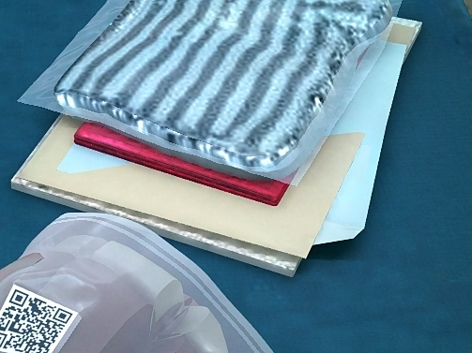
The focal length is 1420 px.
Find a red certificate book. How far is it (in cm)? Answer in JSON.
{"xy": [122, 142], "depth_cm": 102.3}
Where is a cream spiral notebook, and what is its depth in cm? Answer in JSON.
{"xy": [132, 189], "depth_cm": 99.8}
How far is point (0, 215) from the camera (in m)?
0.99
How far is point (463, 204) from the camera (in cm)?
102.3
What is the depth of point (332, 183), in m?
1.01
